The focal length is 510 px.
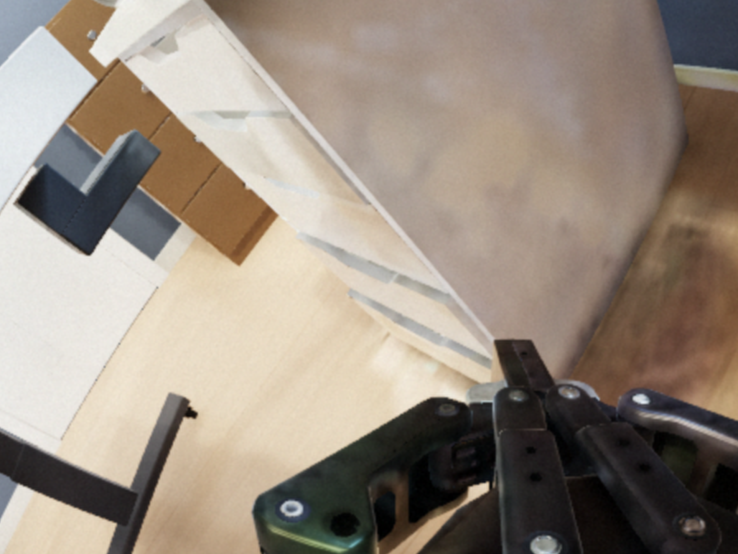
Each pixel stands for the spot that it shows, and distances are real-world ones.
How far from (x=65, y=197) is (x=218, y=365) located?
3.784 feet

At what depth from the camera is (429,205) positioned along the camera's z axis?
0.449 m

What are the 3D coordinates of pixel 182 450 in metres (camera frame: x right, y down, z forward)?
(-0.493, 0.447, 1.213)

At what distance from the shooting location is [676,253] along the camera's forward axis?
2.375 feet

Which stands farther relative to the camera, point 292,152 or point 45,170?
point 292,152

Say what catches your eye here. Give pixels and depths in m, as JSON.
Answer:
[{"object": "desk drawer", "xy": [280, 144], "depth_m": 0.430}]

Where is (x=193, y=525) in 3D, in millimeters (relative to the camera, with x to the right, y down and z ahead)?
(-418, 570, 1040)

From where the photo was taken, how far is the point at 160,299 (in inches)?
70.20

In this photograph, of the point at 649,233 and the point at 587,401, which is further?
the point at 649,233

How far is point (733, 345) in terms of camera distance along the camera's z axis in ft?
1.933

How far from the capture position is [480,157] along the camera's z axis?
1.548 feet

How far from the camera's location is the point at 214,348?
1371 millimetres

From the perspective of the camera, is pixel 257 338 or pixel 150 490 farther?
pixel 257 338

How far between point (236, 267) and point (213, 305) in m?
0.138

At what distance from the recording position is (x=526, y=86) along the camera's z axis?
484 mm

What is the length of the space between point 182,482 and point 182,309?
64.5cm

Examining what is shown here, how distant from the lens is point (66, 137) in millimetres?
1496

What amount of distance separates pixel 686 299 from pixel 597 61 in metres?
0.388
